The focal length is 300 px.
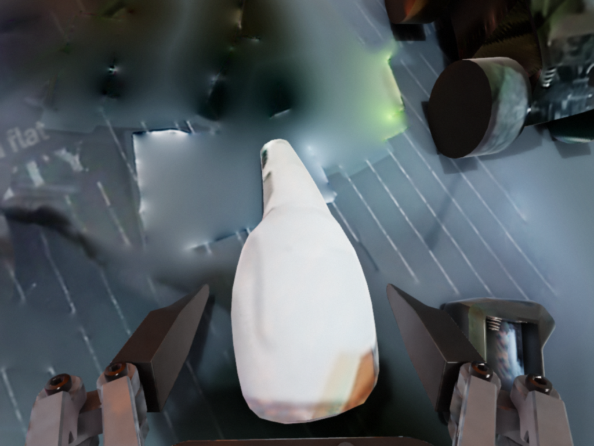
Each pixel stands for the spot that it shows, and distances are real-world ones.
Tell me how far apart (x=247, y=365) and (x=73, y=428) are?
0.06 meters

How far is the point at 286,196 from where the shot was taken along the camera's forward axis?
16.3cm

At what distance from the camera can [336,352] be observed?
118 millimetres

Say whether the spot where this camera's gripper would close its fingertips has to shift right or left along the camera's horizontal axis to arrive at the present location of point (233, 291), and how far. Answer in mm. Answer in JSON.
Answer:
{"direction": "left", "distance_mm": 30}

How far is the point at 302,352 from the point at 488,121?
0.553 ft

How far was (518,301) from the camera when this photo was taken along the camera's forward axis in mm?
182

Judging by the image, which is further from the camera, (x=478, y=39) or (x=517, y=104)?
(x=478, y=39)

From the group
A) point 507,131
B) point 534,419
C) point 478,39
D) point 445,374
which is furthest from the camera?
point 478,39

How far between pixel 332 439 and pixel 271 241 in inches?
3.26

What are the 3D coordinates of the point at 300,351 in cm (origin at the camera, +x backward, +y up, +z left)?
(-11.6, -4.9, -0.1)

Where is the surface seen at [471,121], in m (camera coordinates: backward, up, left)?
(-0.193, 0.064, -0.110)

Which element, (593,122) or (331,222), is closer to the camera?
(331,222)

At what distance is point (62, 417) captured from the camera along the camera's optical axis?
6.5 centimetres

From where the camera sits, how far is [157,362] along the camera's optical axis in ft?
0.31

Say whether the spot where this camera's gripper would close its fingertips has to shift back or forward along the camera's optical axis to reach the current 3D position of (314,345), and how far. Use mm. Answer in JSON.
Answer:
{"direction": "back", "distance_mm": 40}

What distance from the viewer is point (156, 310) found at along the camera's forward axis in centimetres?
11.6

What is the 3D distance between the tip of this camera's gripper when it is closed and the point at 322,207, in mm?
41

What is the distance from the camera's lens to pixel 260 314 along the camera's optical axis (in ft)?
0.41

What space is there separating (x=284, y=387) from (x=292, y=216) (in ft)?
0.23

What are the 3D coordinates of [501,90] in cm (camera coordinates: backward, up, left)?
(-17.7, 7.7, -11.9)

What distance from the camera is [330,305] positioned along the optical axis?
12.2 centimetres

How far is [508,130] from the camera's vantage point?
7.37 inches

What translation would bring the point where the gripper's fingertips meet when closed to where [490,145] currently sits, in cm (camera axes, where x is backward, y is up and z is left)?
(-3.7, 7.9, -12.3)

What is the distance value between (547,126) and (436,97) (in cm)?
10.9

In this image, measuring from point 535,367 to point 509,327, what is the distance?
2.2 cm

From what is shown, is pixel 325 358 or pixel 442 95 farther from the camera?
pixel 442 95

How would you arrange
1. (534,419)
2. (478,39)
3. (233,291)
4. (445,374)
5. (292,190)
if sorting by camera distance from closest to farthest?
(534,419) → (445,374) → (233,291) → (292,190) → (478,39)
